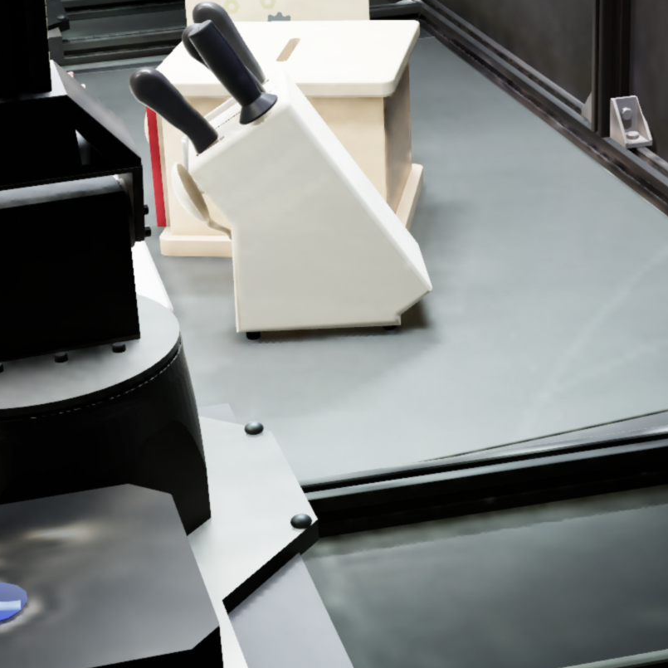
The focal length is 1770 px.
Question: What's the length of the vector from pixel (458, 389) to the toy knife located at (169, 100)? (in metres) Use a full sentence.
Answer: The estimated distance from the toy knife located at (169, 100) to pixel (458, 389) is 0.210 m.

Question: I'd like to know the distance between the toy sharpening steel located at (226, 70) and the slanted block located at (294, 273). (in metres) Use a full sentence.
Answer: Taking depth into account, the toy sharpening steel located at (226, 70) and the slanted block located at (294, 273) are 0.115 m apart.

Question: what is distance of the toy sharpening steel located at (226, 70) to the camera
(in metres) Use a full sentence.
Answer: The estimated depth of the toy sharpening steel located at (226, 70) from the camera is 0.908 m.

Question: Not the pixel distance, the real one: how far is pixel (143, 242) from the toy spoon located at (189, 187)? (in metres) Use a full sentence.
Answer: The distance from pixel (143, 242) to the toy spoon located at (189, 187) is 0.148 m.

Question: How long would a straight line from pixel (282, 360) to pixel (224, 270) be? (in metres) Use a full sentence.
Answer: The straight-line distance between pixel (282, 360) and pixel (224, 270) is 0.141 m.

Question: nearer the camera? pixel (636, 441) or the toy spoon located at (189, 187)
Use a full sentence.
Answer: Out of pixel (636, 441) and the toy spoon located at (189, 187), closest to the camera is pixel (636, 441).

